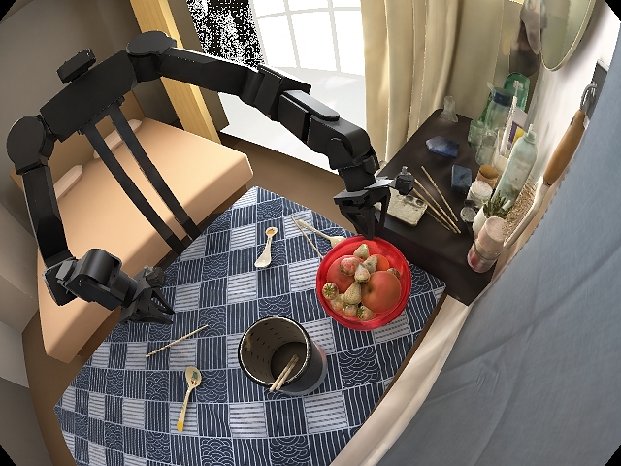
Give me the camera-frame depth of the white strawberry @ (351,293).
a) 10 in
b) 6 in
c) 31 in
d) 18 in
d
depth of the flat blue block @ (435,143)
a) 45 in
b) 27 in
b
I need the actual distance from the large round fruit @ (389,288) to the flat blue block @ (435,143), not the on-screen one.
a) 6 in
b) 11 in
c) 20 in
c
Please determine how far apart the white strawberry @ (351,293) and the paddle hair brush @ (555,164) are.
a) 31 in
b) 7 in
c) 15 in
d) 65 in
c
